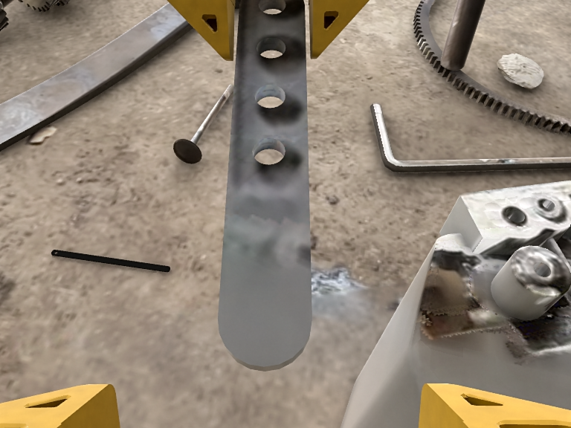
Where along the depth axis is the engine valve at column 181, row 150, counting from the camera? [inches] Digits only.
22.8
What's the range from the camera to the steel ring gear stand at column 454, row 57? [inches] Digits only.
27.2
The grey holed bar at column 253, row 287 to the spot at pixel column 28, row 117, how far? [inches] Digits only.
22.9
